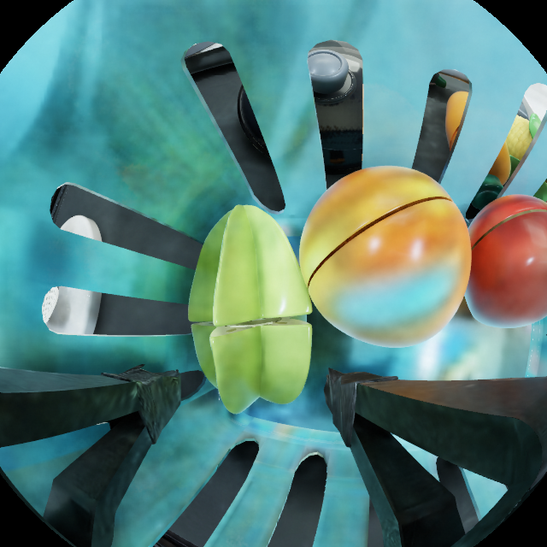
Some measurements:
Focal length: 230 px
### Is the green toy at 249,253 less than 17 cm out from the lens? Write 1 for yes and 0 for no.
1

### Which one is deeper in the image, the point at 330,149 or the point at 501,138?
The point at 330,149

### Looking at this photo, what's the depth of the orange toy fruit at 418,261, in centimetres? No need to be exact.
Roughly 4 cm

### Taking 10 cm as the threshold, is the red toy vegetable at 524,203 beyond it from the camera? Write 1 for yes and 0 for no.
0

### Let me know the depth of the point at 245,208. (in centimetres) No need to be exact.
Roughly 9 cm

